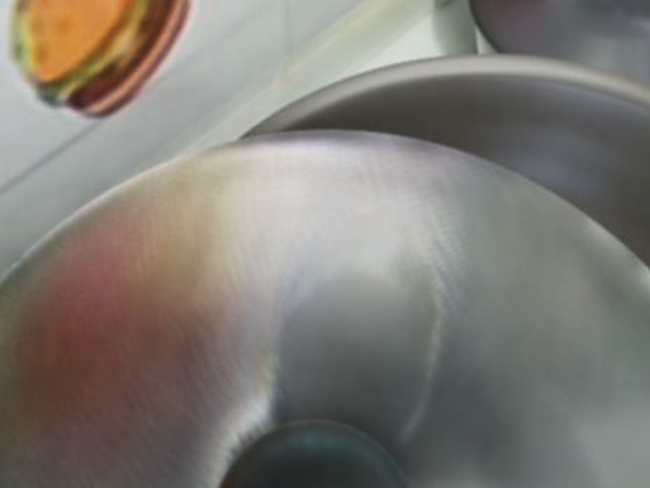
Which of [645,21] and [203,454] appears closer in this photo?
[203,454]

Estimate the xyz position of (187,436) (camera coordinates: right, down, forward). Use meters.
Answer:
(-0.047, 0.066, 0.169)

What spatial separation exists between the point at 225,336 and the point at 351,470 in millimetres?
75

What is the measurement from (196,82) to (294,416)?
0.888 feet

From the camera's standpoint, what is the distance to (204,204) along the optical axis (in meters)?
0.224

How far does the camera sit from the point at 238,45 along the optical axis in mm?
375

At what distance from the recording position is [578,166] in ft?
0.954

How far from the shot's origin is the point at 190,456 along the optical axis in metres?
0.166

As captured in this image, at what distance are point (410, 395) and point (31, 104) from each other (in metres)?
0.252

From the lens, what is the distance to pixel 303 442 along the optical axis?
13.3 centimetres

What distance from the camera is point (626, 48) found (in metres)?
0.387

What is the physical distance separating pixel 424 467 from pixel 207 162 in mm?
162

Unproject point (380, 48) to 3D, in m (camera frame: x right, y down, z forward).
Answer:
(0.051, -0.177, 0.491)

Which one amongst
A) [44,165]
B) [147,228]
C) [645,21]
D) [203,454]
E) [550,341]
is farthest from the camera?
[645,21]

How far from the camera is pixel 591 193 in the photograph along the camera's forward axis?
0.965ft

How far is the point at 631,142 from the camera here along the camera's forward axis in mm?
274

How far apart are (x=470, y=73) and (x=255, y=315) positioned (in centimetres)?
17.3

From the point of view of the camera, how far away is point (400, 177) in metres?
0.229

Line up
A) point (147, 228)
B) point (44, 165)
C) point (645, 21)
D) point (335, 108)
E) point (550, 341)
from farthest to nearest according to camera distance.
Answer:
1. point (645, 21)
2. point (44, 165)
3. point (335, 108)
4. point (147, 228)
5. point (550, 341)

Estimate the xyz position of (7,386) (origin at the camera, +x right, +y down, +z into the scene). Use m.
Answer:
(-0.121, 0.055, 0.192)

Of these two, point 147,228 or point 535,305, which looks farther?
point 147,228

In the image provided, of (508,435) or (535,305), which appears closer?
(508,435)

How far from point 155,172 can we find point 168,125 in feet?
0.466
